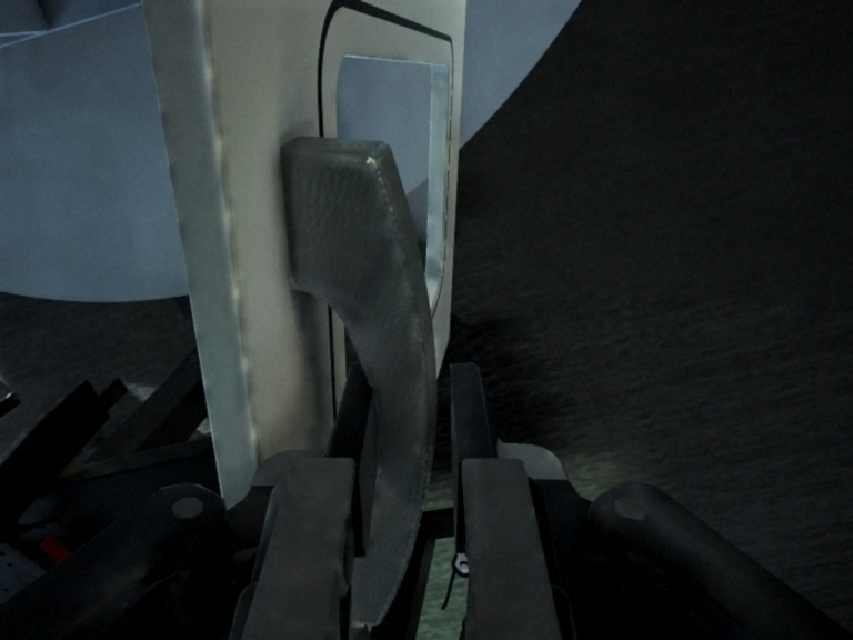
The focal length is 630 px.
Measured along the approach axis, the fingertips are short of the spot at pixel x=393, y=15 by 0.082 m.
To aim the arm at the spot at pixel x=391, y=13, jog it 0.007 m left and 0.079 m up.
The gap from the gripper tips to the spot at pixel x=389, y=3 is around 0.112 m.
The side-to-side move that centers the gripper on the spot at pixel x=393, y=15 is 0.007 m left.
Looking through the camera, the spot at pixel x=391, y=13 is about 0.180 m away.
